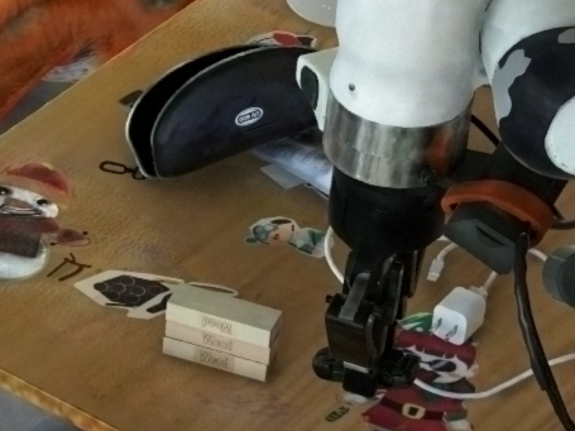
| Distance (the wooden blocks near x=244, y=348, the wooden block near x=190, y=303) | 0.05 m |
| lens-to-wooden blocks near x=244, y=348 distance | 2.34 m |
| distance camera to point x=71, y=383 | 2.33 m |
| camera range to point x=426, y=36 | 2.03 m |
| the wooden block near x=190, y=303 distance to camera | 2.34 m |
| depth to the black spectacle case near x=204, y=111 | 2.48 m |
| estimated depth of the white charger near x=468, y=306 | 2.39 m |
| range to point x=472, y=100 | 2.10 m |
